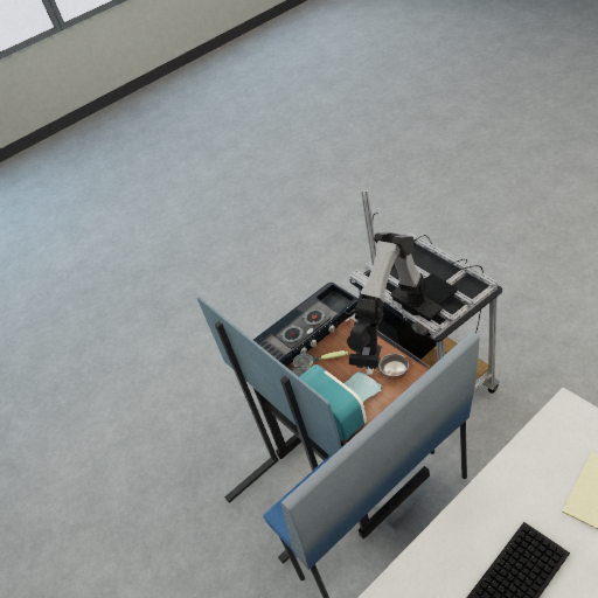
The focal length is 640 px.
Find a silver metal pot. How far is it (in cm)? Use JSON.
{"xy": [391, 366], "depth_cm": 219.6}
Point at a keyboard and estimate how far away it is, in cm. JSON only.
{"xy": [541, 557], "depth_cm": 161.7}
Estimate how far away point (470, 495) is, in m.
1.783
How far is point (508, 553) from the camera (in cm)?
163.4
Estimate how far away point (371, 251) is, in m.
2.486
